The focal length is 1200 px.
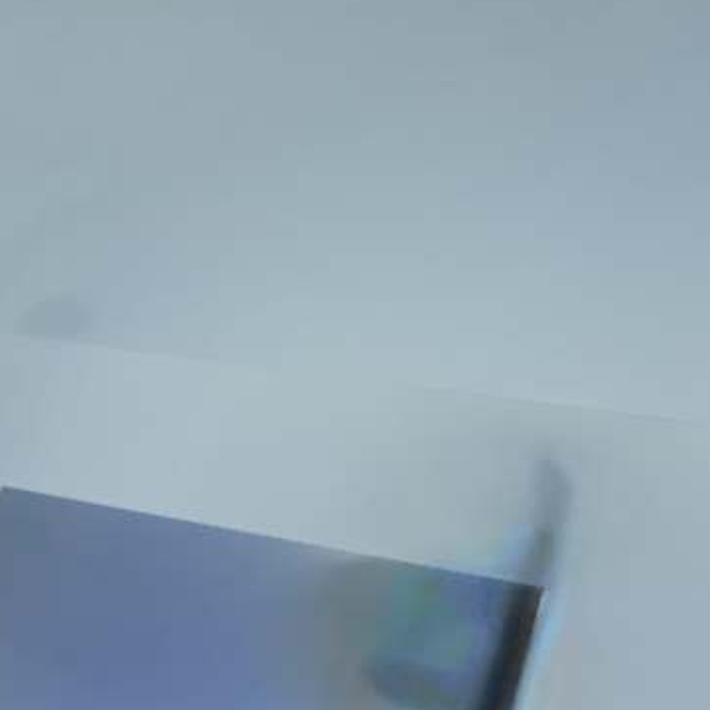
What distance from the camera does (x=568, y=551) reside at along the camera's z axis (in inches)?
6.41

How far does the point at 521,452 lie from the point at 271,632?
4.3 centimetres

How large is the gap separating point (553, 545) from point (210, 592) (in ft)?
0.16

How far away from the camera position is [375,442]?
0.602ft

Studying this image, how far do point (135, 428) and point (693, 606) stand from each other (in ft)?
0.31

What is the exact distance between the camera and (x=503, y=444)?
176mm

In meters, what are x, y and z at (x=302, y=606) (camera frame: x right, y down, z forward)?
(-0.007, 0.035, 0.170)

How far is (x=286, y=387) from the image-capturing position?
0.642 ft

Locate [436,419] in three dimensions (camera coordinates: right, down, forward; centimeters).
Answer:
(1.3, 1.0, 18.3)

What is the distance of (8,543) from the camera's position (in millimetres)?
192

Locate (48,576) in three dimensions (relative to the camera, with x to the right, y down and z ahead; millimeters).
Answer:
(-46, 33, 186)

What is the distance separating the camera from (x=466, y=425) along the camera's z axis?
181 mm

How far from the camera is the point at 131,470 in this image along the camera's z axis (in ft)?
0.64

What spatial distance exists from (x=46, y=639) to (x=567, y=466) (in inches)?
3.12

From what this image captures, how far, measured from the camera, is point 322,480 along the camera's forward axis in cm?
18.2

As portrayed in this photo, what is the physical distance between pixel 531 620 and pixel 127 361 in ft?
0.29

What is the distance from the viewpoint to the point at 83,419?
20.5cm

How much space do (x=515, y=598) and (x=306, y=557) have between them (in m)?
0.03
